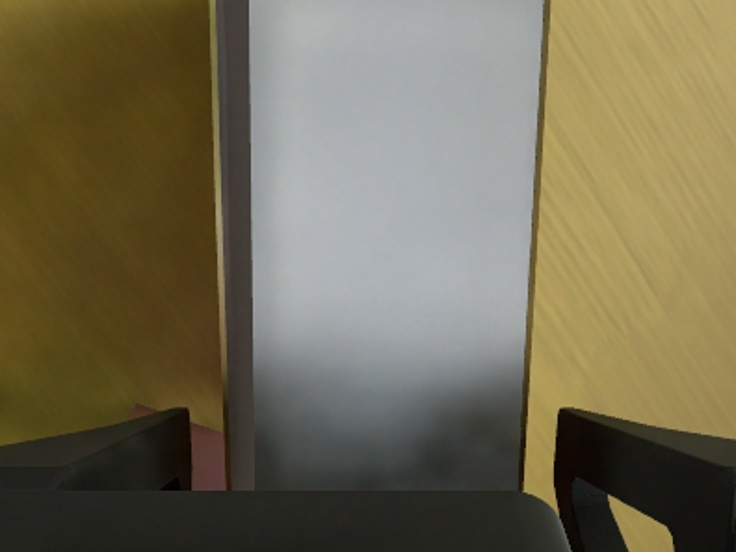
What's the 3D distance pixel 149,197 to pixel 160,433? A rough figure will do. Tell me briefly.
I'd say 27 cm.
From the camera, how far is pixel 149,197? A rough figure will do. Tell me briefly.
Approximately 42 cm.
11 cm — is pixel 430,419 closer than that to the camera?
No.
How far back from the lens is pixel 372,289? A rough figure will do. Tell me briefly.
Pixel 372,289 sits about 16 cm away.
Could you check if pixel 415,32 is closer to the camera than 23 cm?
Yes.
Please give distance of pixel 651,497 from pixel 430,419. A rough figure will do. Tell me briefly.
They're about 3 cm apart.
